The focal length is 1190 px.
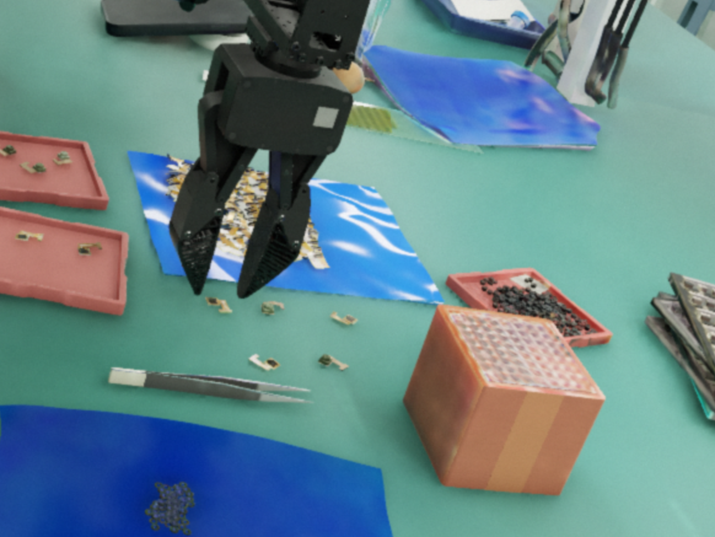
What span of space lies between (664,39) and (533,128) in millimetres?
712

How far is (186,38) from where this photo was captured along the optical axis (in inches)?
50.05

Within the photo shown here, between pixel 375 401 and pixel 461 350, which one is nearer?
pixel 461 350

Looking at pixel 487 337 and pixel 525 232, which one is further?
pixel 525 232

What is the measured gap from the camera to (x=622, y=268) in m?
1.106

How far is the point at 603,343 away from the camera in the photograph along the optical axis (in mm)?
957

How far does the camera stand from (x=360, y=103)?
1.269 m

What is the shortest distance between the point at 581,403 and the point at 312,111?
241 mm

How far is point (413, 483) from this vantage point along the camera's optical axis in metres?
0.719

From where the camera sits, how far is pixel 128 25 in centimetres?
120.0

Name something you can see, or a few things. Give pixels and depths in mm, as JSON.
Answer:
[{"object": "tray", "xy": [9, 181], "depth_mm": 873}, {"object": "blue plastic bag", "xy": [471, 111], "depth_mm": 1346}, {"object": "black tweezers", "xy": [168, 380], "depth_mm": 716}, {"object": "blue sheet", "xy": [64, 490], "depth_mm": 609}]

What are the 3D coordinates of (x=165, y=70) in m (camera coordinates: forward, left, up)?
(1.182, 0.193, 0.198)

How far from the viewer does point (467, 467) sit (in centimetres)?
72.1

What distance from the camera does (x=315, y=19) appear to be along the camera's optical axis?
0.687m

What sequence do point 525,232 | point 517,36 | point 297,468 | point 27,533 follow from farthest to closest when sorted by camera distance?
point 517,36 > point 525,232 > point 297,468 > point 27,533

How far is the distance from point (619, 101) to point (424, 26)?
0.904ft

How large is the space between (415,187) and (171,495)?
0.551 metres

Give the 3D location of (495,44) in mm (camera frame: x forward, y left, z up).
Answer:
(1627, -188, 305)
